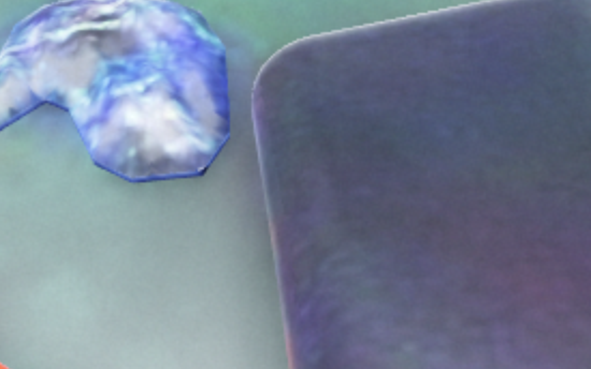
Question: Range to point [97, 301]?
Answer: 22.9 centimetres

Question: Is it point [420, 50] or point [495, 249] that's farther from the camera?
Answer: Point [420, 50]

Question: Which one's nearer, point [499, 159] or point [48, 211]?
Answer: Point [499, 159]

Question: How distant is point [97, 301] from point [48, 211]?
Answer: 2.6 centimetres

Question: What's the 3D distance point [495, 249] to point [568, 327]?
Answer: 1.9 centimetres

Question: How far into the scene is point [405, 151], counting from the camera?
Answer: 21.0 centimetres

